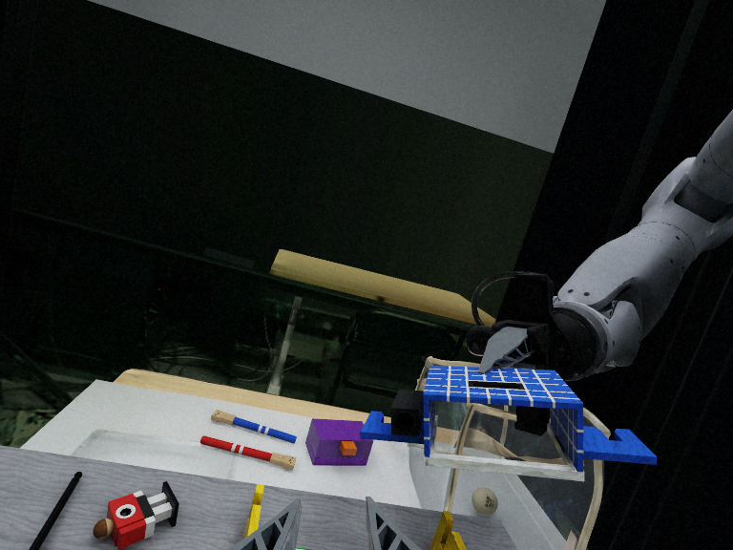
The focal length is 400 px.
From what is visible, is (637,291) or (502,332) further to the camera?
(637,291)

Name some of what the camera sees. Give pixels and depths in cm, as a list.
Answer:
- blue goal (564,411): 25.9 cm
- red keeper (131,528): 26.6 cm
- purple box (345,442): 64.8 cm

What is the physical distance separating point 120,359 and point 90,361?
109mm

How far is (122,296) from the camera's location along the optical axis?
1.477 m

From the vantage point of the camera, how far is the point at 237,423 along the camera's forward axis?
677mm

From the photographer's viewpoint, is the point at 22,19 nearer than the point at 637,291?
No

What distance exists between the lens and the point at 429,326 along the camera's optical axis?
166.0 centimetres

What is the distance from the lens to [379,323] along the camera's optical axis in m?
1.707

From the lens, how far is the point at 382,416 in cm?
31.7

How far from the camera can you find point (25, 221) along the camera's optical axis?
1.362 meters

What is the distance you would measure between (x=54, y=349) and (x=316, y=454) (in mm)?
1435

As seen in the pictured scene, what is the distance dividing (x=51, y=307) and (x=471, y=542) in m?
1.735

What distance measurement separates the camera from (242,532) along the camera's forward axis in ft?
1.003

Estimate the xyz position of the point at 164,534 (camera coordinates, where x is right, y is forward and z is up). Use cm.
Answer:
(-14.7, 28.5, -18.8)

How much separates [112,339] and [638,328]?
1.746 m

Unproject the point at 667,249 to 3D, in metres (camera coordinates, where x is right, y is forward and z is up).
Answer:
(0.366, 0.494, 0.030)

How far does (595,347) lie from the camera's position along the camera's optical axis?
0.384 metres

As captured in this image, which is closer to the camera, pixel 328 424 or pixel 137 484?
pixel 137 484
